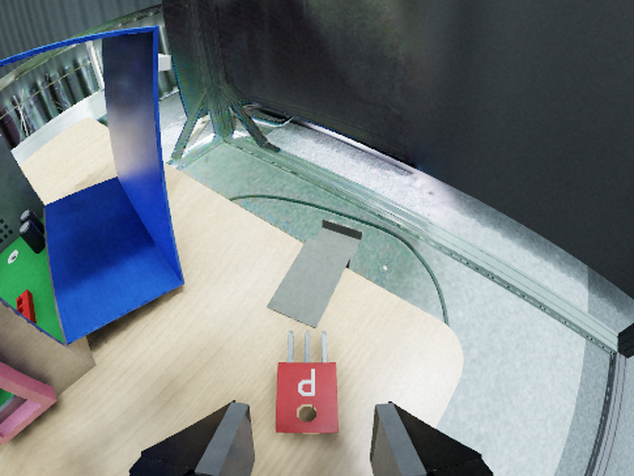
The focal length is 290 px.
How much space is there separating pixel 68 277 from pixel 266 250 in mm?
130

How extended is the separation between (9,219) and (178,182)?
167mm

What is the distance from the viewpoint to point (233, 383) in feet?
0.401

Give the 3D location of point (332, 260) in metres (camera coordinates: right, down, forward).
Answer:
(0.009, 0.013, 0.165)

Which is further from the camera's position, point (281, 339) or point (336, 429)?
point (281, 339)

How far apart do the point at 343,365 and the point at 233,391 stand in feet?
0.178

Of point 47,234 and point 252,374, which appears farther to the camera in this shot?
point 47,234

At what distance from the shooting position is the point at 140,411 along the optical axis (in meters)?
0.108

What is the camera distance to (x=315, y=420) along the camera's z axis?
10.3cm

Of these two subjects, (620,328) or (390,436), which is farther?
(620,328)

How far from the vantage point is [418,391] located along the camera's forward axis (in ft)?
0.389

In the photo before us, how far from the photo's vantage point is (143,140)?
11.0 centimetres

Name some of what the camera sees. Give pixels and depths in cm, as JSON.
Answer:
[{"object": "red transistor", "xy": [310, 386], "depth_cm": 11.2}, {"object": "case", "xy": [92, 271], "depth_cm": 13.8}]

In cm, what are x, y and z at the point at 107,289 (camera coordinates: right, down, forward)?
(-11.9, 3.0, 13.2)

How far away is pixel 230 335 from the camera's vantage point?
0.454 feet

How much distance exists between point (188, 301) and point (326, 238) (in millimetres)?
97

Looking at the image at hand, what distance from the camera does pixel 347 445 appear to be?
104 mm

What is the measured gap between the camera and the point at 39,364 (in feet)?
0.283
